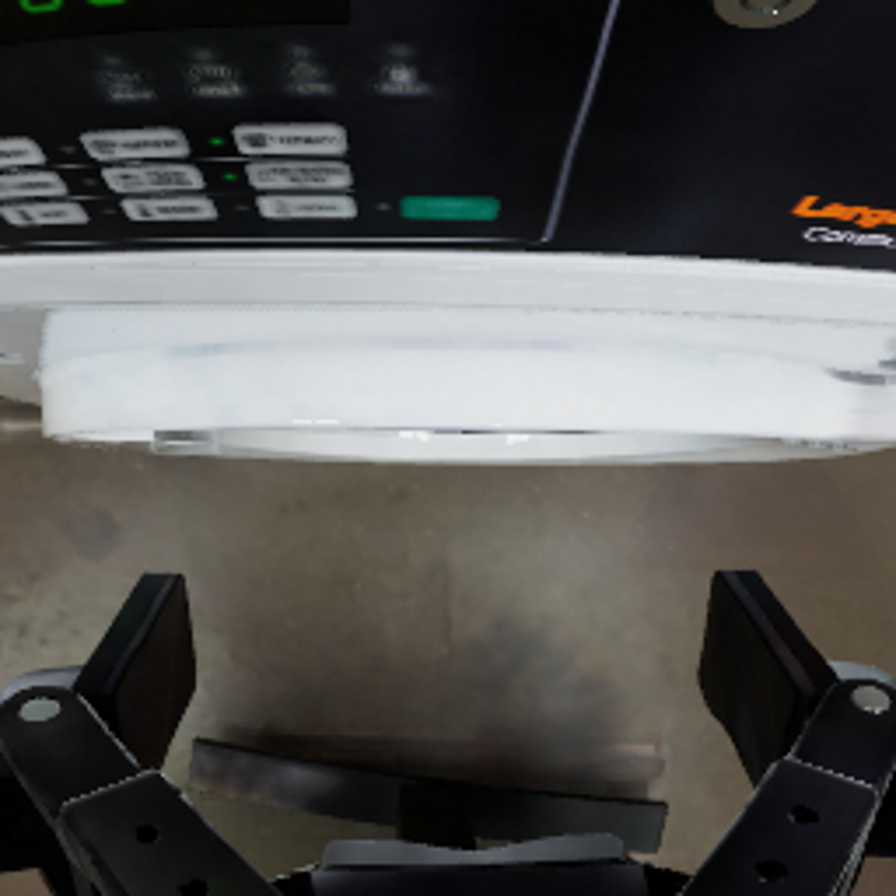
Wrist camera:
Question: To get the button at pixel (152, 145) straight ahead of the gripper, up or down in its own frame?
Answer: up

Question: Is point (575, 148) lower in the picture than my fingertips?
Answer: no

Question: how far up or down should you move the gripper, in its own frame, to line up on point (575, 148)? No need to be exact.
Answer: up by 0.07 m

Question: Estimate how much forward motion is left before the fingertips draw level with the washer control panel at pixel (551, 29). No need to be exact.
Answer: 0.02 m

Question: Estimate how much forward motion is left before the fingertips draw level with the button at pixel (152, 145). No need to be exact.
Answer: 0.05 m

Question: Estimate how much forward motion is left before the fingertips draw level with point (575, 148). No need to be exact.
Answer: 0.05 m

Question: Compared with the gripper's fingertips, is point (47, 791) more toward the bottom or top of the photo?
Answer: bottom

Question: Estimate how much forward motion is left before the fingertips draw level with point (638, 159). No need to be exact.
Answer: 0.05 m

